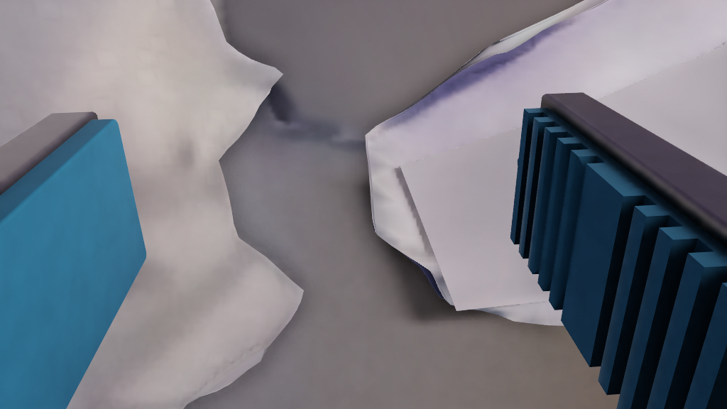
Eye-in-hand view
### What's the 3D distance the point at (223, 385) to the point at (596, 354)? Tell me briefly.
They're about 0.178 m apart.

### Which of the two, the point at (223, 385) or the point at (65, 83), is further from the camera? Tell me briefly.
Probably the point at (223, 385).

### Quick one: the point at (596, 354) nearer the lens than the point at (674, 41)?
Yes

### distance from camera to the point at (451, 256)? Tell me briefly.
Its depth is about 0.213 m.

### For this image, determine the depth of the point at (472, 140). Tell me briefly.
Estimated at 0.212 m.

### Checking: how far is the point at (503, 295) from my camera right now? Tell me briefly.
It's roughly 0.215 m from the lens.

